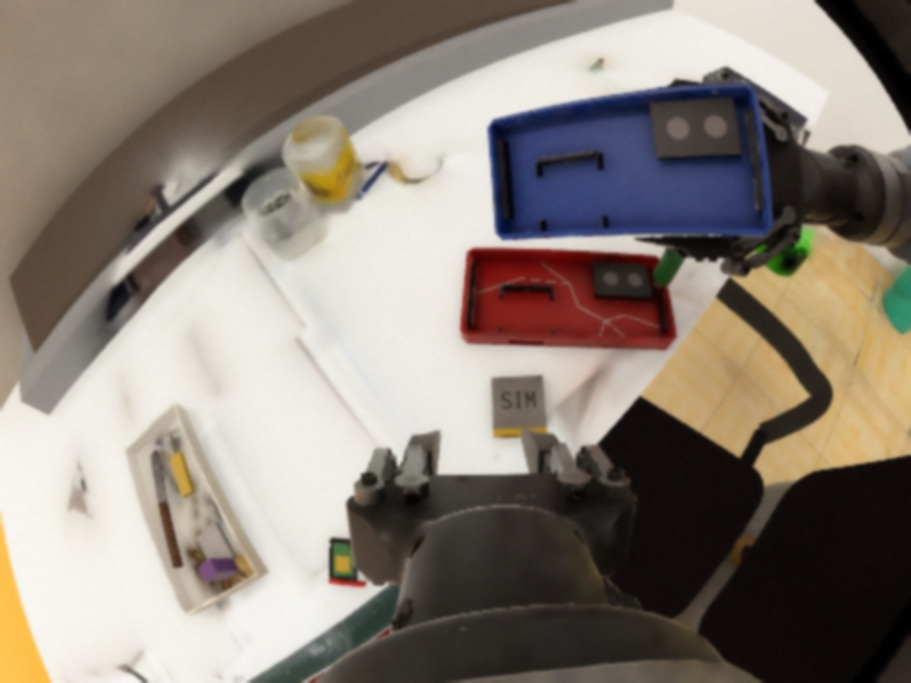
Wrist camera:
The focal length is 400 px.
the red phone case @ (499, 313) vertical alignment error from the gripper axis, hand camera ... up by 7.2 cm
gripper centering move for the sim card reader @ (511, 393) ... right by 2.4 cm, up by 1.5 cm
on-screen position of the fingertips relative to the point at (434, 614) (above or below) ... above
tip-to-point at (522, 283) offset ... right by 3.8 cm, up by 9.8 cm, forward by 10.4 cm
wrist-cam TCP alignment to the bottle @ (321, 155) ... left by 14.5 cm, up by 22.4 cm
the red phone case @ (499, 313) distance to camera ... 31.8 cm
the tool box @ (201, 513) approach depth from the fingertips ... 2.5 cm
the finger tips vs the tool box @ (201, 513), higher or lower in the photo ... higher
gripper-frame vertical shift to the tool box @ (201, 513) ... down by 9.2 cm
